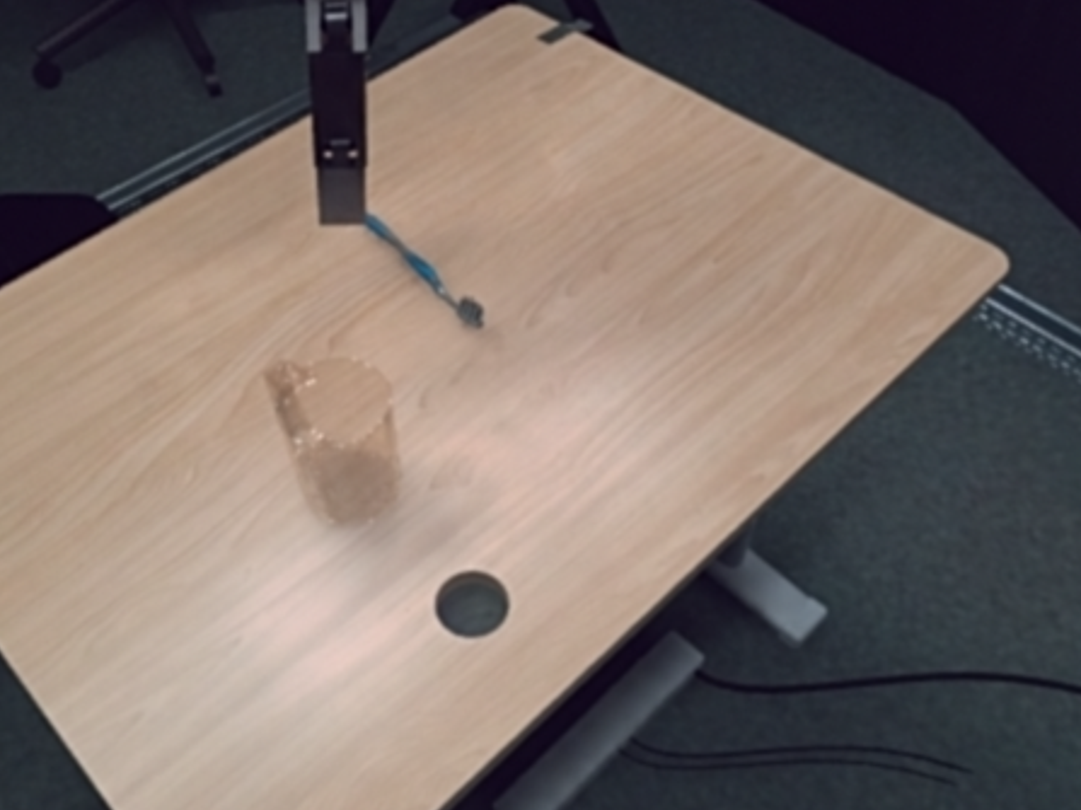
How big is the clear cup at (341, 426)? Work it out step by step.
Physical size ~ 12.0 cm
Edge pixels: (319, 360), (373, 522)
Size in pixels = sqrt((373 - 319)**2 + (522 - 360)**2) = 171 px
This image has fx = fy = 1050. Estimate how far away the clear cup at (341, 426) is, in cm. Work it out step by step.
Depth = focal length * physical size / size in pixels = 1050 * 12.0 / 171 = 73.7 cm
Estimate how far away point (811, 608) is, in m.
1.343
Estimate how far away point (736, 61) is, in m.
2.131
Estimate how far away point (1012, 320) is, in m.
1.609
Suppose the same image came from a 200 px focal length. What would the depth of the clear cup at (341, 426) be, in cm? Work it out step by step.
Depth = focal length * physical size / size in pixels = 200 * 12.0 / 171 = 14.0 cm
